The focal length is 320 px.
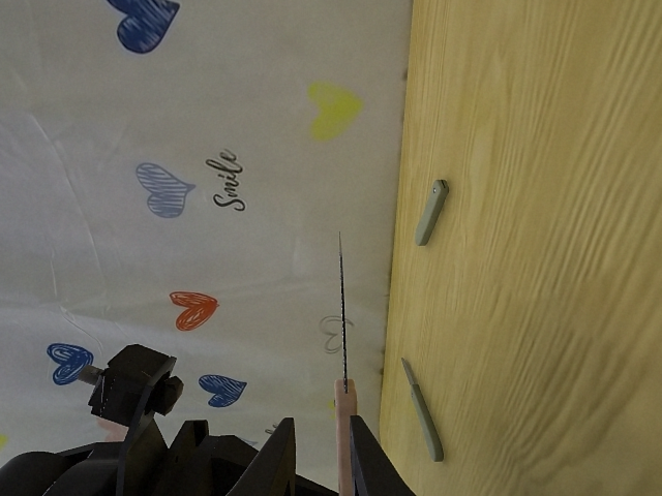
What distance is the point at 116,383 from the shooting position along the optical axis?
0.467 ft

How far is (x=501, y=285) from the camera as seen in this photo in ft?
0.755

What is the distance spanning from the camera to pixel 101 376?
14.2 cm

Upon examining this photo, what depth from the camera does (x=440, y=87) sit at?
1.095 feet

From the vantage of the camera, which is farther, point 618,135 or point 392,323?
point 392,323

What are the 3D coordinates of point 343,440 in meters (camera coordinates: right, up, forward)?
(0.006, -0.091, 0.153)

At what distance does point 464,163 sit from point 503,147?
0.059 m

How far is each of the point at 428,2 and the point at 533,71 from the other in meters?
0.241

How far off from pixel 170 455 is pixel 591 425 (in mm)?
222

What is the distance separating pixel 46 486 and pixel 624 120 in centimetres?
33.7

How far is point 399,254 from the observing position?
0.527 meters

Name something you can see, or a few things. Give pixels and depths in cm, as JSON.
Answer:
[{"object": "green folding knife", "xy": [428, 220], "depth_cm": 35.0}, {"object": "pink folding knife", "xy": [349, 399], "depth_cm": 15.0}]

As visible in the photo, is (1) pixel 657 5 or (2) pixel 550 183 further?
(2) pixel 550 183

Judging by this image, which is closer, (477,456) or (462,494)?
(477,456)

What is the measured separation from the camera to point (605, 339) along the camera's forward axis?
146 mm

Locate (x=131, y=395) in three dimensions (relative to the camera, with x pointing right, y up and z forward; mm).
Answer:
(-89, -66, 144)

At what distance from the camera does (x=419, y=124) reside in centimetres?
40.5

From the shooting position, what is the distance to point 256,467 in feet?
0.221
